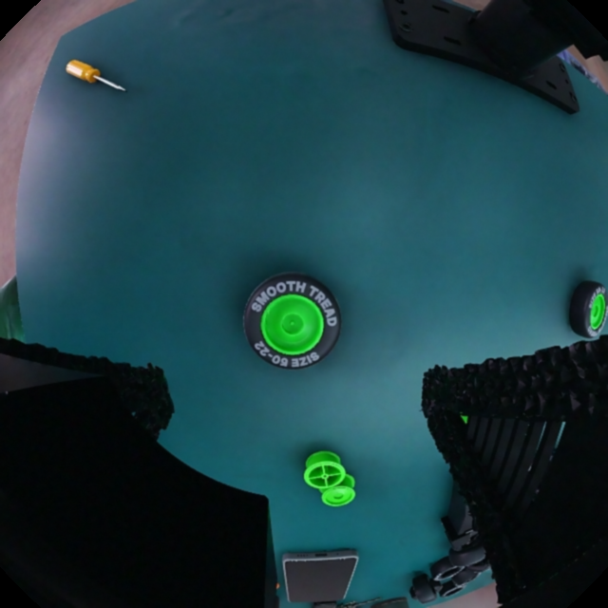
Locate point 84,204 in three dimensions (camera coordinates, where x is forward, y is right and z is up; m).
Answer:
(0.140, -0.152, 0.068)

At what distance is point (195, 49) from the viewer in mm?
122

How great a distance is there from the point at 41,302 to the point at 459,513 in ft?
1.320

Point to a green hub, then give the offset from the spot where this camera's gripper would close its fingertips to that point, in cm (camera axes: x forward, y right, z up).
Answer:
(292,314), offset (4.9, -0.3, 2.7)

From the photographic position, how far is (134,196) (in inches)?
5.56

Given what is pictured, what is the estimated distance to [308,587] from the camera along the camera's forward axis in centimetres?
21.0

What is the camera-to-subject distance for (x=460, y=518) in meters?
0.171

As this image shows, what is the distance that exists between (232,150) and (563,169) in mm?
263

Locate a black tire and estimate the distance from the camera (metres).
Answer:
(332, 321), 0.135 metres

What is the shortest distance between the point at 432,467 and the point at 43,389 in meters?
0.249

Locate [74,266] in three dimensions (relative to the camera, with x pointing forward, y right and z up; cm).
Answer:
(14.8, -16.2, 2.7)

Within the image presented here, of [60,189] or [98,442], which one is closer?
[98,442]

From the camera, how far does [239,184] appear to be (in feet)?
0.469

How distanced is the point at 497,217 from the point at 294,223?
0.447 feet

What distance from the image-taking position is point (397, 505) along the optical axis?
0.193 metres

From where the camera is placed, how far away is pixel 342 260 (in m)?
0.153

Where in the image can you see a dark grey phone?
[332, 579]

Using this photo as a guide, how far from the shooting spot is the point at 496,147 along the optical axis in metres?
0.139

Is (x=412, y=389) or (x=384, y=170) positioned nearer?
(x=384, y=170)

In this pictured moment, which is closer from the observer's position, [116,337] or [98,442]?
[98,442]
